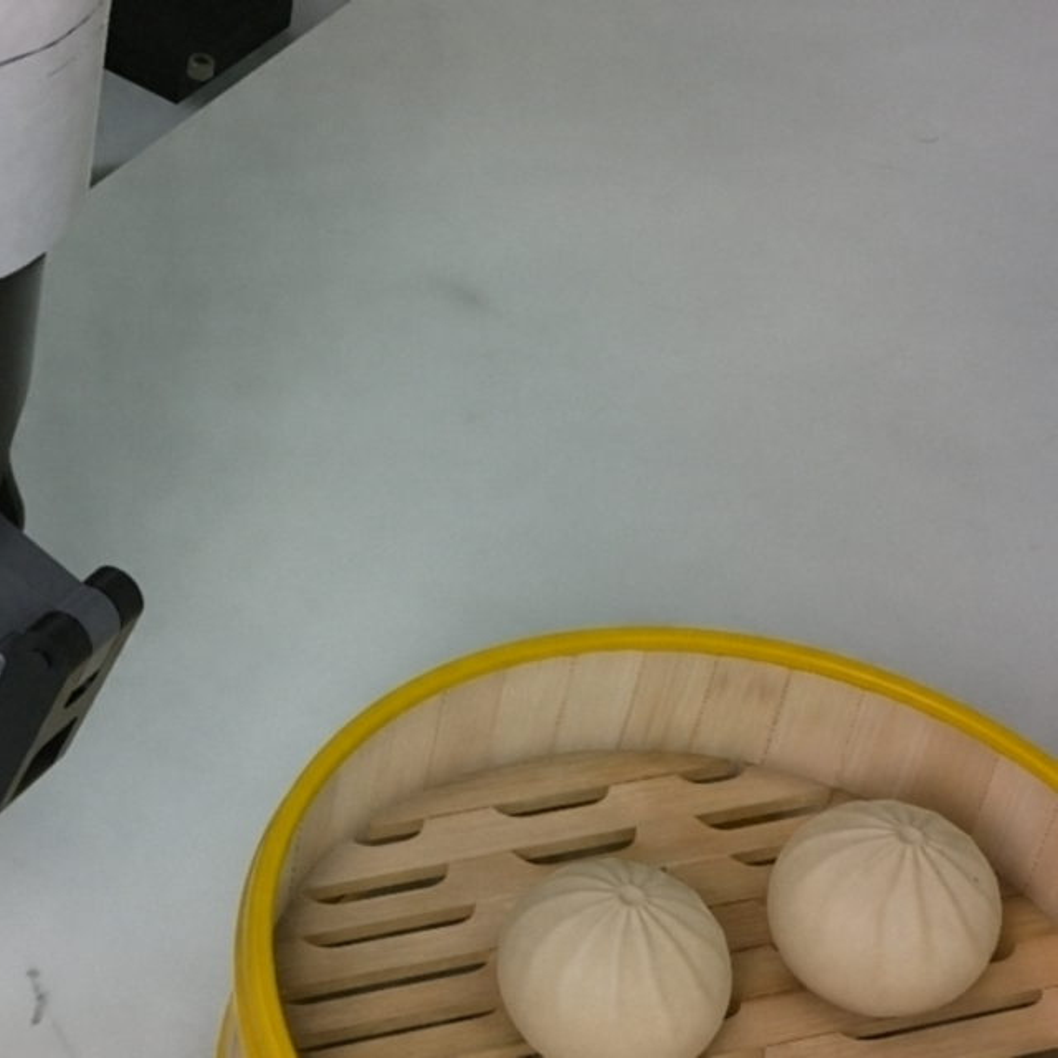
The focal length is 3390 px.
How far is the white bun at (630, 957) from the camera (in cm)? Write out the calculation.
Real size ≈ 5.0 cm
Opposite edges: (498, 957), (729, 957)
Size in pixels = 729 - 498 = 231 px
Depth = focal length × real size / size in pixels = 3390 × 5.0 / 231 = 73.4 cm
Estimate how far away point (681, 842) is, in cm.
80.3
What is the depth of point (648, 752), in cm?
82.4
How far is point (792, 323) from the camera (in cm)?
100.6
